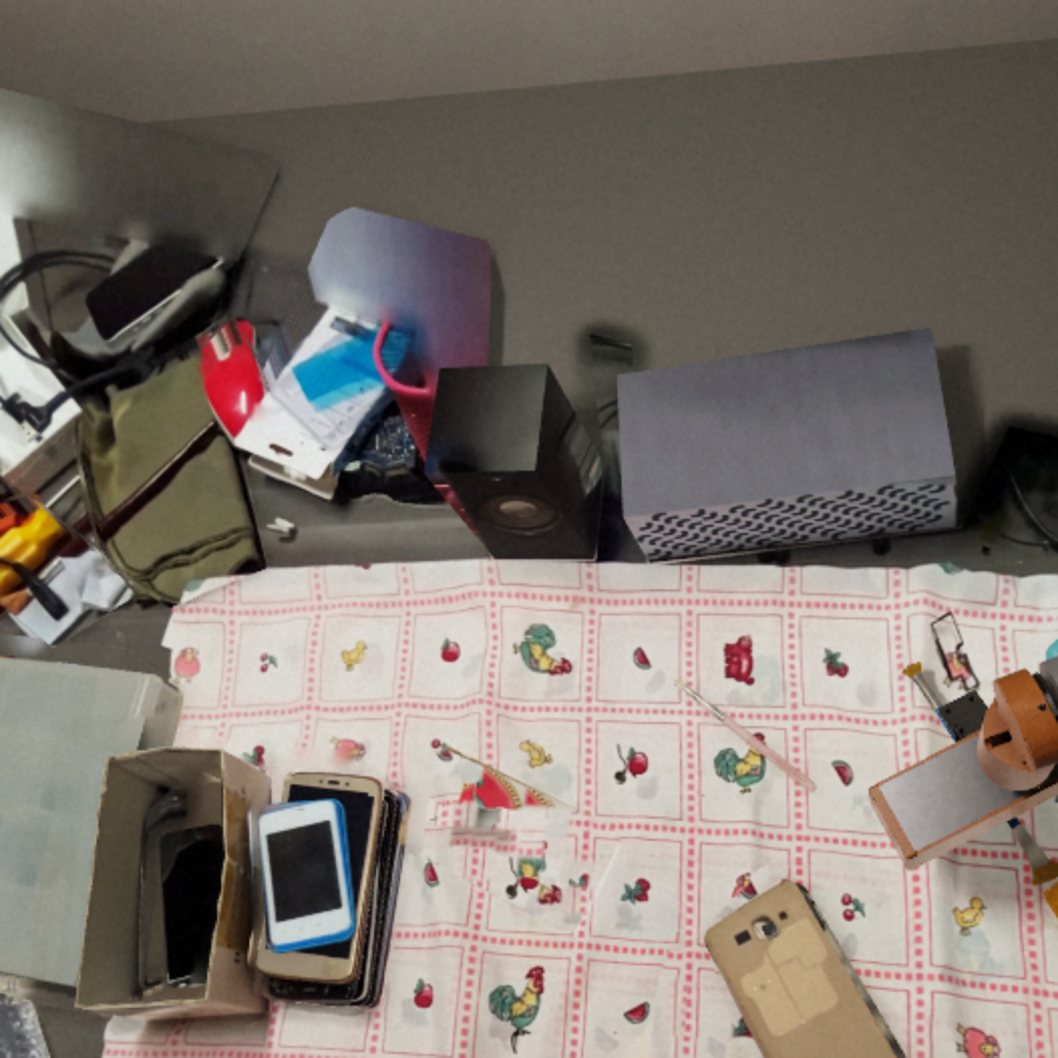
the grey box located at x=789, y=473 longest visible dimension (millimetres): 235
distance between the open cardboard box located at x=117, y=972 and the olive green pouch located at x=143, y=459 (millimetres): 442
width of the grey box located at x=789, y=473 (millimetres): 147
